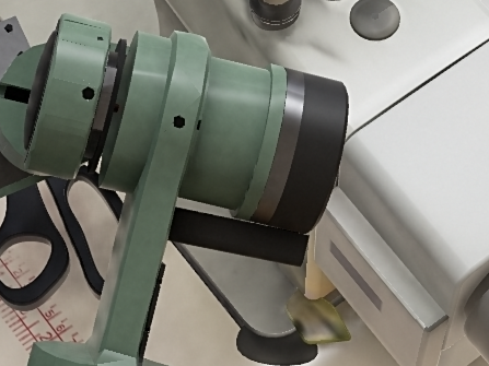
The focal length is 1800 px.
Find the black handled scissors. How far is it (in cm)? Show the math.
Position in the image: (20, 220)
Opposite edges: (5, 216), (45, 301)
Span in the image = sqrt((45 - 5)^2 + (301 - 216)^2) = 94 px
Actual span: about 5.1 cm
Depth = focal length * actual span / span in the image = 1800 * 5.1 / 94 = 97.7 cm
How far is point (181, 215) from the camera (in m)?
0.62
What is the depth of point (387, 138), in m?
0.78
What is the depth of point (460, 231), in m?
0.76
